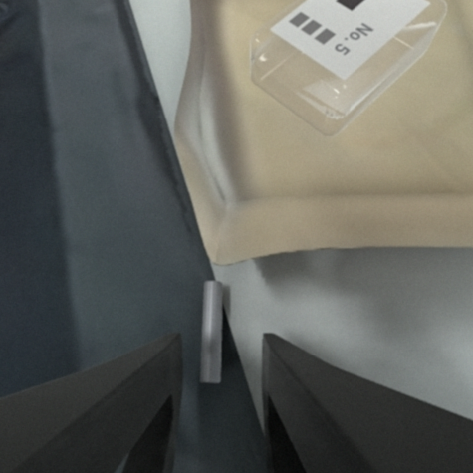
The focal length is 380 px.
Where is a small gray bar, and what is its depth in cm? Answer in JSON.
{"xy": [214, 358], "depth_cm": 10.0}
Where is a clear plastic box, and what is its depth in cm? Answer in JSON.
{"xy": [343, 36], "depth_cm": 11.8}
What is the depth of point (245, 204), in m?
0.118
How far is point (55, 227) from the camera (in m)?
0.121
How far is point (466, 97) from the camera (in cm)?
13.8
